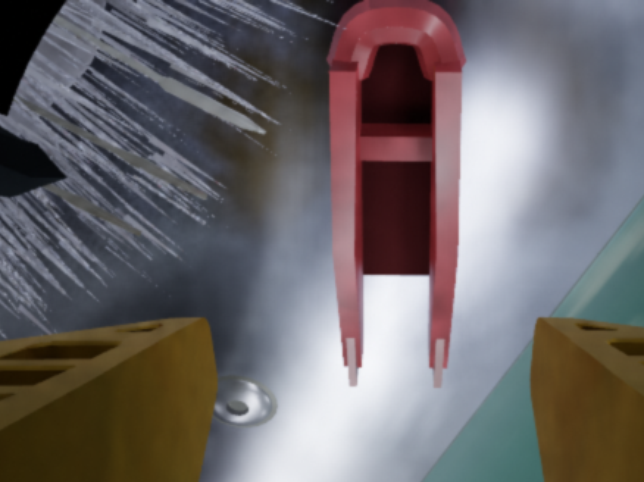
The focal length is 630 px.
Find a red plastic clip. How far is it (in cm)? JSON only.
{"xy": [381, 234], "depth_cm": 11.1}
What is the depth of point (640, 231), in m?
0.14
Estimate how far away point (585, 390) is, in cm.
7.1
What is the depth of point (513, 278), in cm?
12.1
